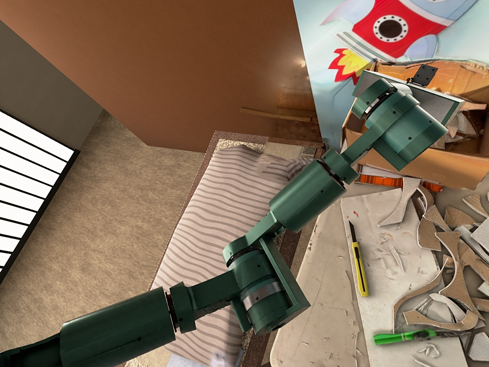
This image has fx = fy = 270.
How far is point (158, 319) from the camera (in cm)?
31.4
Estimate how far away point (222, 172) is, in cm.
104.4
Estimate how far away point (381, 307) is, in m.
0.596
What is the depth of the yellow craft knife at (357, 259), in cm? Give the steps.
Actual span ≈ 16.7 cm
Edges: (352, 224), (364, 296)
Span in the image = √((364 − 352)² + (296 − 224)²) = 73 px
Depth = focal length × actual span / span in the image = 270 × 16.7 / 73 = 61.8 cm
